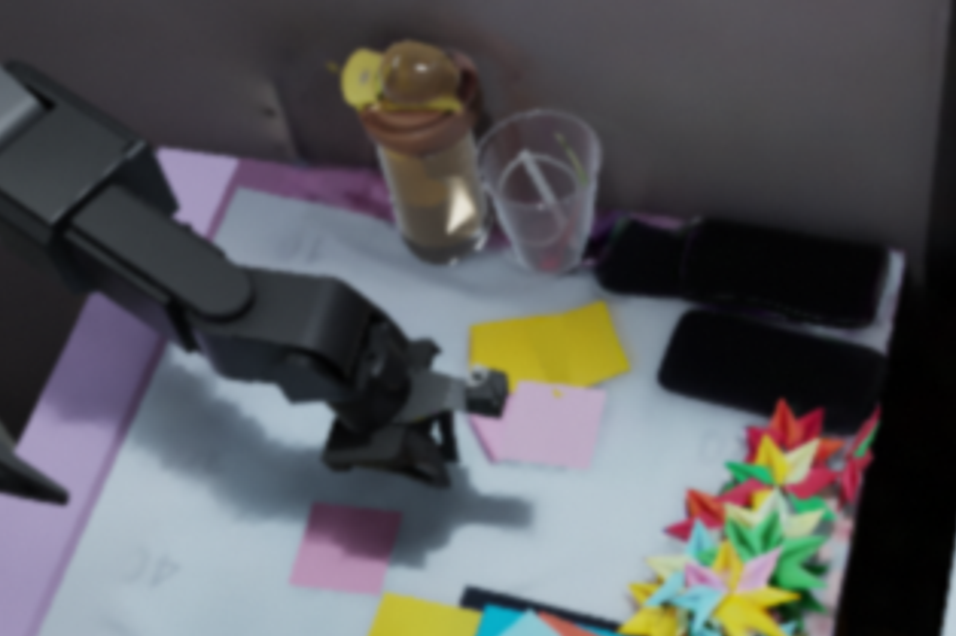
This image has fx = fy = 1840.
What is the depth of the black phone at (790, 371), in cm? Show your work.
Real span ≈ 17.5 cm
Edges: (670, 341), (879, 393)
Apparent span = √((879 − 670)² + (393 − 341)²) = 215 px
Depth = focal length × real span ÷ apparent span = 1840 × 17.5 ÷ 215 = 149.8 cm
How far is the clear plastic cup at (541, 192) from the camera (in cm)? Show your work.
Real span ≈ 9.1 cm
Edges: (499, 213), (602, 162)
Apparent span = √((602 − 499)² + (213 − 162)²) = 115 px
Depth = focal length × real span ÷ apparent span = 1840 × 9.1 ÷ 115 = 145.6 cm
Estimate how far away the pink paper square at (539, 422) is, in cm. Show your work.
Real span ≈ 7.1 cm
Edges: (508, 418), (596, 430)
Apparent span = √((596 − 508)² + (430 − 418)²) = 89 px
Depth = focal length × real span ÷ apparent span = 1840 × 7.1 ÷ 89 = 146.8 cm
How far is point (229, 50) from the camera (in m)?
1.496
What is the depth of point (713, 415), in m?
1.454
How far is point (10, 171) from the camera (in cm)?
127.4
